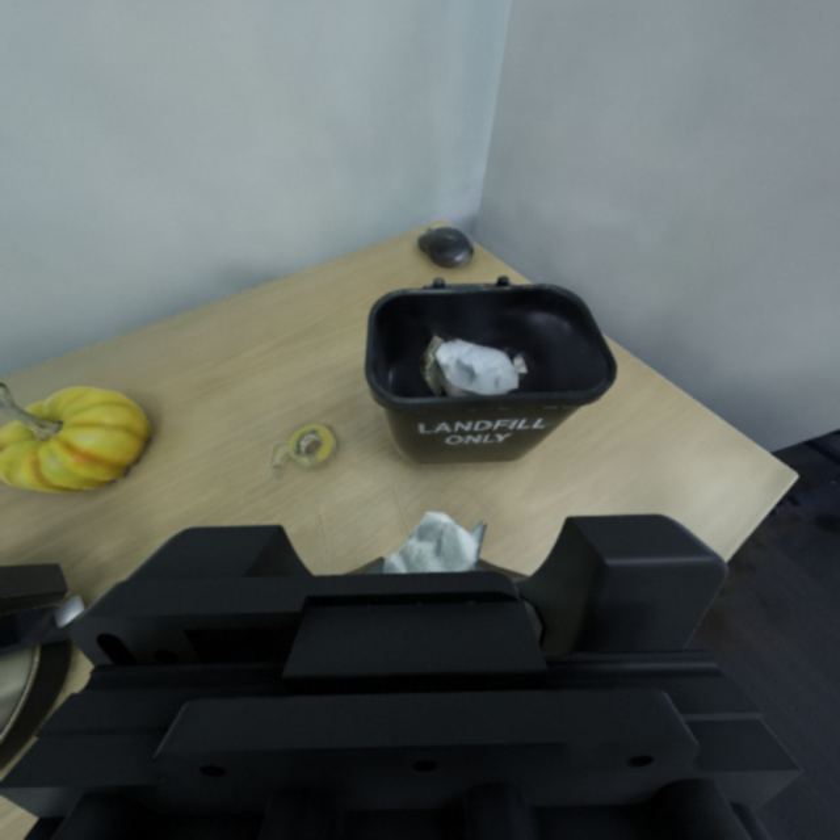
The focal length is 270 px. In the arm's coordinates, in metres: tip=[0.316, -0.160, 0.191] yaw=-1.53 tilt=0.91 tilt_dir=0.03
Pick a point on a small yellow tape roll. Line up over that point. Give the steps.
Small yellow tape roll: pixel (324, 439)
Going straight down, the gripper lands at: (423, 566)
Offset right in the picture ≈ -0.118 m
Offset up in the picture ≈ 0.143 m
Picture right, in the arm's axes = (cos(yaw), sin(yaw)) = (cos(-1.53), sin(-1.53)) = (0.041, -0.999)
Picture up, in the arm's axes = (-sin(yaw), cos(yaw)) = (0.999, 0.041)
Move = offset right × picture right + offset up × picture up = -0.118 × (0.041, -0.999) + 0.143 × (0.999, 0.041) = (0.138, 0.124) m
Target = tip + move = (0.316, -0.160) + (0.138, 0.124) = (0.454, -0.036) m
Distance to move = √(0.138² + 0.124²) = 0.186 m
Lined up to begin with (within 0.02 m)? 0.186 ≥ 0.02, so no
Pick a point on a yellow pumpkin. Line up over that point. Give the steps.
Yellow pumpkin: pixel (82, 427)
Going straight down, the gripper lands at: (423, 566)
Offset right in the picture ≈ -0.366 m
Offset up in the picture ≈ 0.143 m
Picture right, in the arm's axes = (cos(yaw), sin(yaw)) = (cos(-1.53), sin(-1.53)) = (0.041, -0.999)
Picture up, in the arm's axes = (-sin(yaw), cos(yaw)) = (0.999, 0.041)
Move = offset right × picture right + offset up × picture up = -0.366 × (0.041, -0.999) + 0.143 × (0.999, 0.041) = (0.128, 0.371) m
Target = tip + move = (0.316, -0.160) + (0.128, 0.371) = (0.444, 0.211) m
Distance to move = √(0.128² + 0.371²) = 0.392 m
Lined up to begin with (within 0.02 m)? 0.392 ≥ 0.02, so no
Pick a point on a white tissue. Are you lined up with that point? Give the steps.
White tissue: pixel (483, 374)
Going straight down, the gripper lands at: (423, 566)
Offset right in the picture ≈ 0.067 m
Offset up in the picture ≈ 0.168 m
Picture right, in the arm's axes = (cos(yaw), sin(yaw)) = (cos(-1.53), sin(-1.53)) = (0.041, -0.999)
Picture up, in the arm's axes = (-sin(yaw), cos(yaw)) = (0.999, 0.041)
Move = offset right × picture right + offset up × picture up = 0.067 × (0.041, -0.999) + 0.168 × (0.999, 0.041) = (0.171, -0.060) m
Target = tip + move = (0.316, -0.160) + (0.171, -0.060) = (0.487, -0.220) m
Distance to move = √(0.171² + (-0.060)²) = 0.181 m
Lined up (within 0.02 m)? 0.181 ≥ 0.02, so no
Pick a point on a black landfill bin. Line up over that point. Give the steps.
Black landfill bin: pixel (490, 432)
Going straight down, the gripper lands at: (423, 566)
Offset right in the picture ≈ 0.064 m
Offset up in the picture ≈ 0.103 m
Picture right, in the arm's axes = (cos(yaw), sin(yaw)) = (cos(-1.53), sin(-1.53)) = (0.041, -0.999)
Picture up, in the arm's axes = (-sin(yaw), cos(yaw)) = (0.999, 0.041)
Move = offset right × picture right + offset up × picture up = 0.064 × (0.041, -0.999) + 0.103 × (0.999, 0.041) = (0.106, -0.060) m
Target = tip + move = (0.316, -0.160) + (0.106, -0.060) = (0.422, -0.220) m
Distance to move = √(0.106² + (-0.060)²) = 0.122 m
Lined up to begin with (within 0.02 m)? 0.122 ≥ 0.02, so no
